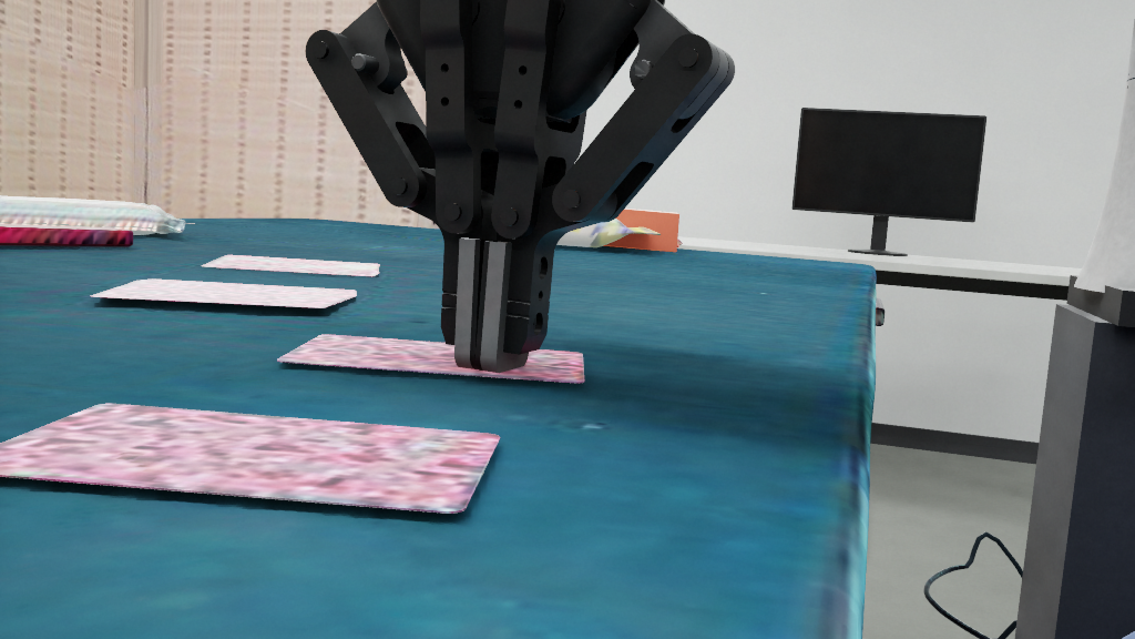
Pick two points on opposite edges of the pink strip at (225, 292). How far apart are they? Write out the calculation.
Physical size ≈ 9.5 cm
Endpoints: (114, 287), (349, 299)
Apparent size = √((349 - 114)² + (299 - 287)²) = 235 px
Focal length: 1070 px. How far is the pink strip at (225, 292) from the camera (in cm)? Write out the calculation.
Distance = focal length × physical size / apparent size = 1070 × 9.5 / 235 = 43.3 cm
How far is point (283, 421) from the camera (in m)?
0.225
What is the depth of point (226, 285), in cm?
49.0
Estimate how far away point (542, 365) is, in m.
0.321
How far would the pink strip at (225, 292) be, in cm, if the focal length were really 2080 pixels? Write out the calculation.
Distance = focal length × physical size / apparent size = 2080 × 9.5 / 235 = 84.1 cm
